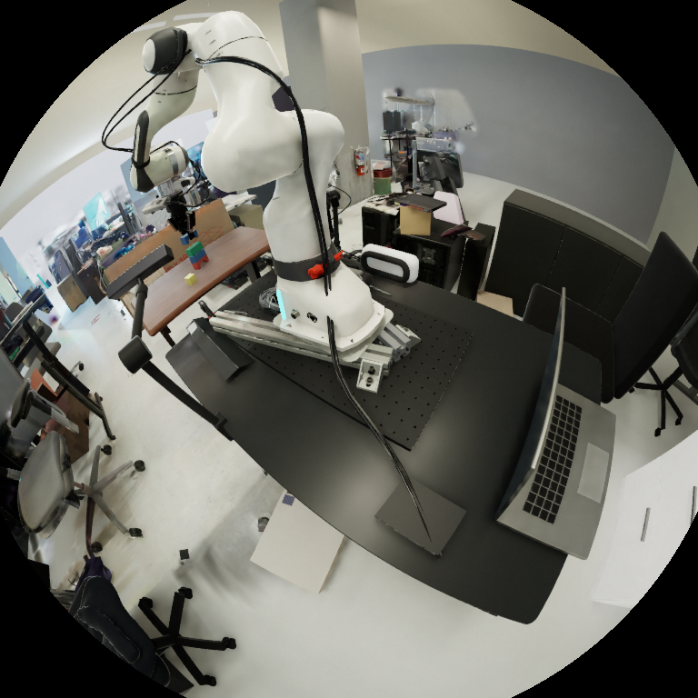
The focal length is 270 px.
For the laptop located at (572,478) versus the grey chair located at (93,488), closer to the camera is the laptop.
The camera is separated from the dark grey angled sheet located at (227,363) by 55 cm.
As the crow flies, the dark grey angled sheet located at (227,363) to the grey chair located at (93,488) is 134 cm.
